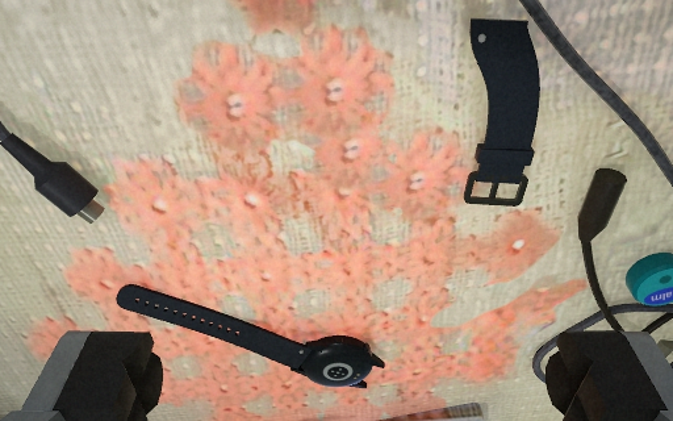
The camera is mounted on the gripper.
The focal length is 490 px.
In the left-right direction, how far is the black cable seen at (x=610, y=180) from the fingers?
right 122 mm

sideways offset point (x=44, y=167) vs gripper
left 134 mm

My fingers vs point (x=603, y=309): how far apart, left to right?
right 150 mm

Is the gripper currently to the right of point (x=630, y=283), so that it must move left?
no

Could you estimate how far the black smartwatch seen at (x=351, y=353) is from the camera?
around 300 mm

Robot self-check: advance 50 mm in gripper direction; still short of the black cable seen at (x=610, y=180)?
yes

